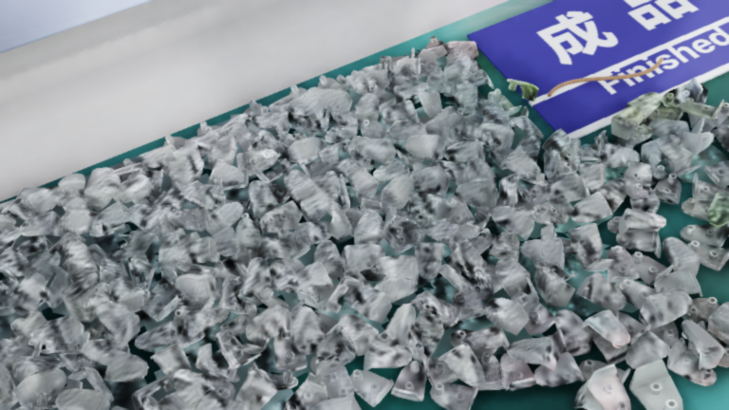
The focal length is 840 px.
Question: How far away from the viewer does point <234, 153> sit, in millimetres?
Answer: Estimated at 612 mm.

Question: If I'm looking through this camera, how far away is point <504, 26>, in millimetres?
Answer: Maybe 708 mm.

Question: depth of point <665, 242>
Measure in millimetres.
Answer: Roughly 525 mm from the viewpoint.

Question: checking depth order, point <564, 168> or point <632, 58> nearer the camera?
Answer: Point <564, 168> is closer to the camera.

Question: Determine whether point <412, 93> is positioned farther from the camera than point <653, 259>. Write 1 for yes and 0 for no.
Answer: 1

